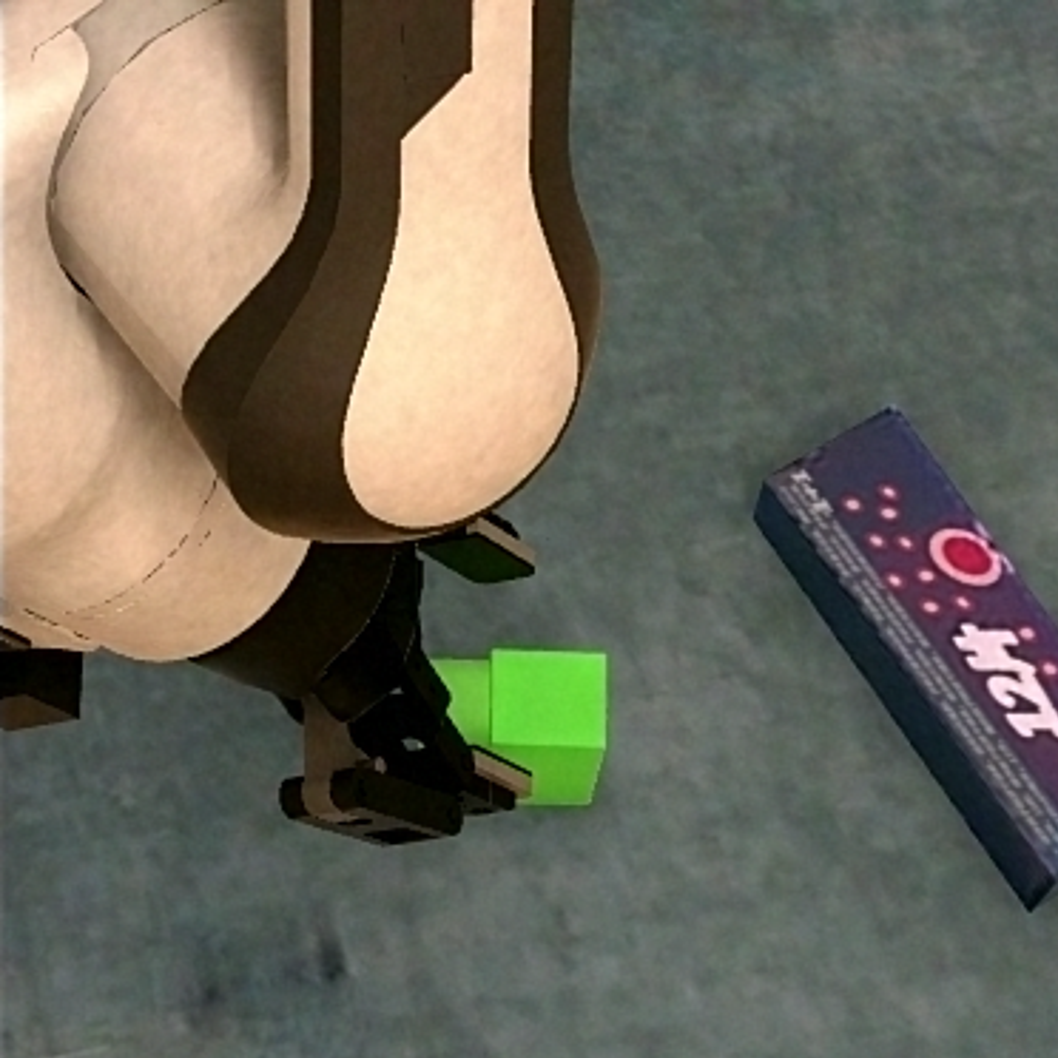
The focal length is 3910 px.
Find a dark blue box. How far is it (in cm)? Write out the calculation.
Position in the image: (982, 718)
Edges: (884, 706), (1035, 600)
Size in pixels = √((1035 - 884)² + (706 - 600)²) = 184 px
True size ≈ 6.1 cm
Distance = focal length × true size / size in pixels = 3910 × 6.1 / 184 = 129.6 cm
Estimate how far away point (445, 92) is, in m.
0.837
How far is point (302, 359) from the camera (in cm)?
86.4
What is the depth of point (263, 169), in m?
0.881
